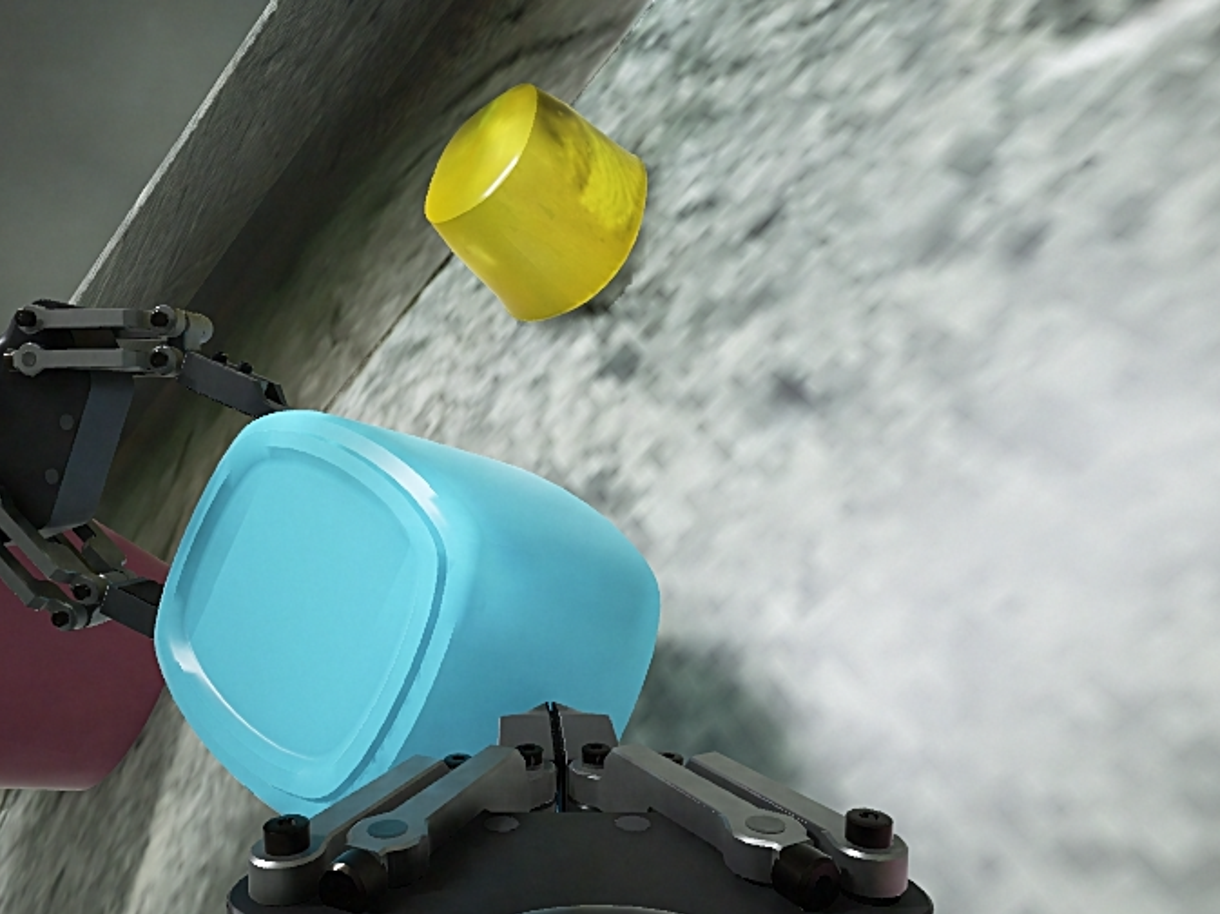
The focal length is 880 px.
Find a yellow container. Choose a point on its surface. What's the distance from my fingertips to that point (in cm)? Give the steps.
Where the fingertips would meet: pixel (548, 707), depth ≈ 23.2 cm
Yellow container: pixel (550, 236), depth ≈ 42.0 cm
Forward = object depth - fingertip depth = 42.0 - 23.2 = 18.8 cm
Right of the fingertips ≈ 0.4 cm
Down from the fingertips ≈ -18.5 cm
Total distance = √(forward² + right² + down²) = √(18.8² + 0.4² + (-18.5)²) = 26.4 cm
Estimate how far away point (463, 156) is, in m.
0.435
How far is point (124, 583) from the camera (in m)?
0.314
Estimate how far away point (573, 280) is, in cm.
43.5
